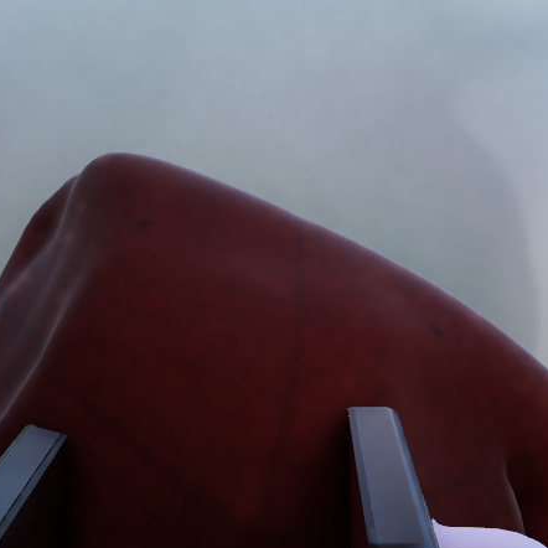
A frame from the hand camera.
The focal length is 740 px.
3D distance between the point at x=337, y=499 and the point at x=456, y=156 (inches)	7.9
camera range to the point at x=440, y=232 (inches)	10.6
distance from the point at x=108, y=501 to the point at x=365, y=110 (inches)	8.4
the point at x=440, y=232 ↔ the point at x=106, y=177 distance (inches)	6.1
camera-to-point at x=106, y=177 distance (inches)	5.7
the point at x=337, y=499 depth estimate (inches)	3.9
